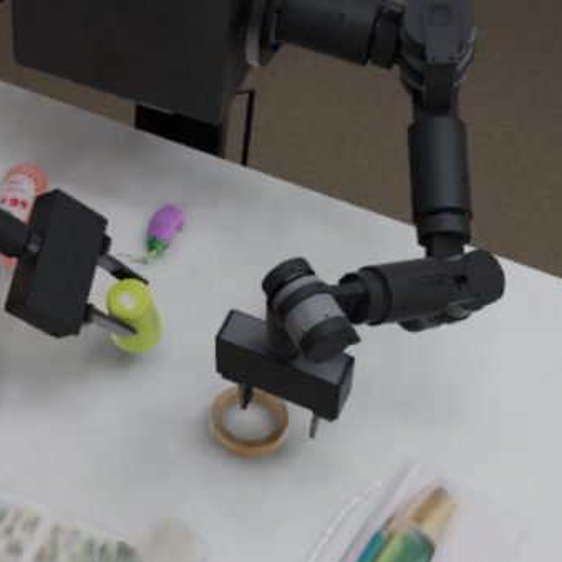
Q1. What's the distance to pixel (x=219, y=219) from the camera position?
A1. Along the camera's viewing axis, pixel (x=219, y=219) is 2.20 metres out.

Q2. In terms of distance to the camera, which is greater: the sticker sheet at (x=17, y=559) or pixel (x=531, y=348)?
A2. Comparing pixel (x=531, y=348) and the sticker sheet at (x=17, y=559), the more distant object is pixel (x=531, y=348).

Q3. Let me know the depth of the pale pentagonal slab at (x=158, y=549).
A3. From where the picture was taken, the pale pentagonal slab at (x=158, y=549) is about 1.84 metres away.

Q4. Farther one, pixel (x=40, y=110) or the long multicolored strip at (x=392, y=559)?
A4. Looking at pixel (x=40, y=110) and the long multicolored strip at (x=392, y=559), the one further back is pixel (x=40, y=110).

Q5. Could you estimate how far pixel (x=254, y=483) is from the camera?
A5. Pixel (x=254, y=483) has a depth from the camera of 1.92 metres.

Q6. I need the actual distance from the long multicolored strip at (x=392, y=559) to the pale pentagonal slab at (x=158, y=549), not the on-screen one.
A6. The direct distance between the long multicolored strip at (x=392, y=559) and the pale pentagonal slab at (x=158, y=549) works out to 0.28 metres.

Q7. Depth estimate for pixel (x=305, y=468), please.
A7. The distance from the camera to pixel (x=305, y=468) is 1.94 metres.

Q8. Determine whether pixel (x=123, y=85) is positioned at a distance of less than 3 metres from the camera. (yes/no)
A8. Yes

